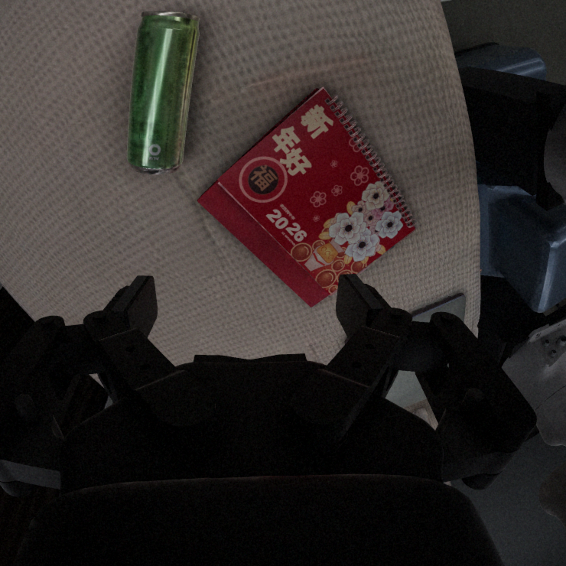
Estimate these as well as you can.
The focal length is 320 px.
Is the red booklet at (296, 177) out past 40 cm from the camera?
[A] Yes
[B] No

B

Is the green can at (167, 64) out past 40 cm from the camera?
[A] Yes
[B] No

B

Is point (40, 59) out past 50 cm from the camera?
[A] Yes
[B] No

B

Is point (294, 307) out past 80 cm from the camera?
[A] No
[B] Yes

A

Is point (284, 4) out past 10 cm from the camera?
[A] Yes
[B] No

A

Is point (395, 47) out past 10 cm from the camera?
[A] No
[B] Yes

B

